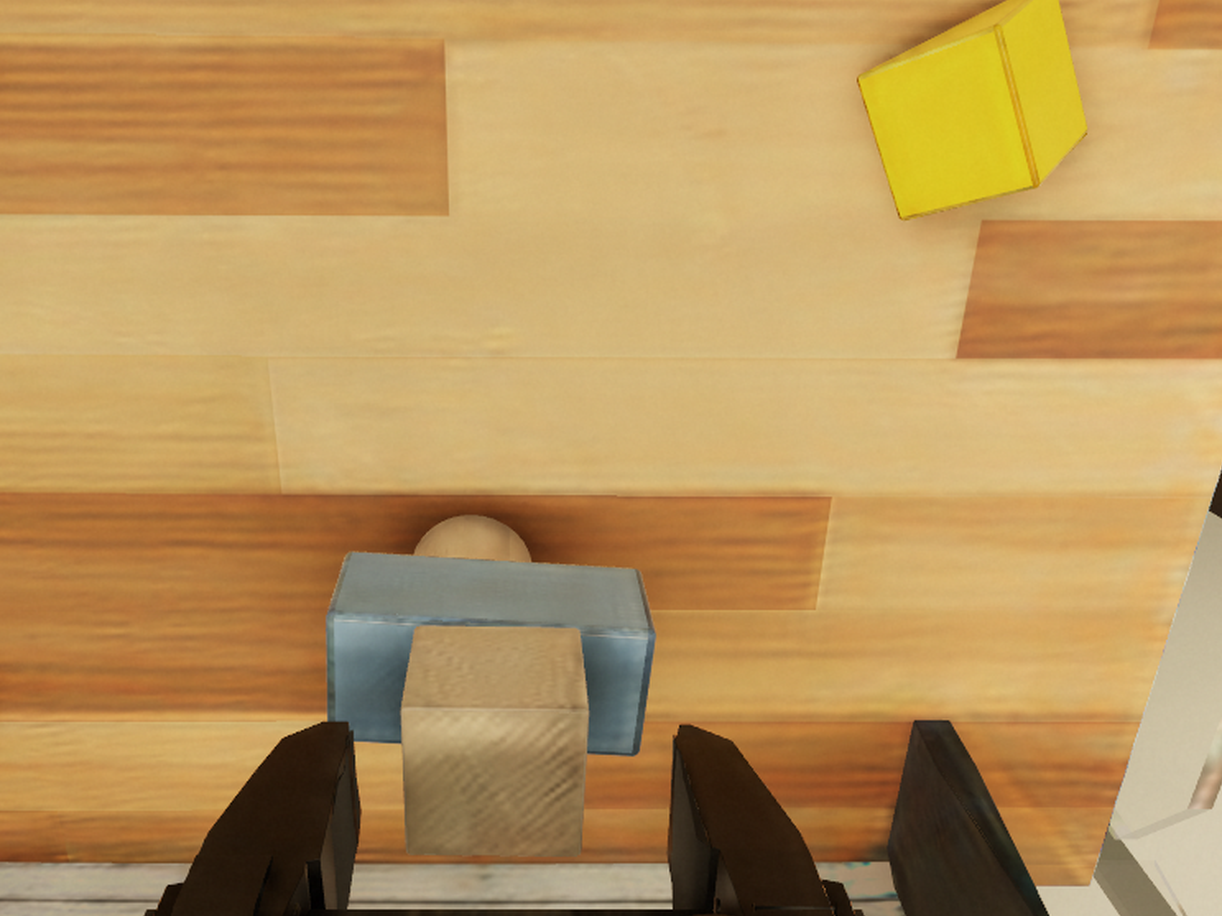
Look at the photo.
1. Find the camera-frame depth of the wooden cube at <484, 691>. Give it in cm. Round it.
18 centimetres
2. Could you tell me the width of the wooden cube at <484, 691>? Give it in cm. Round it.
3 centimetres
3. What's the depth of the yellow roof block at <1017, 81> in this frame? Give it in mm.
192 millimetres
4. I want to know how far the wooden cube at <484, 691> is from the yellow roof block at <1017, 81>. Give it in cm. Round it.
14 centimetres
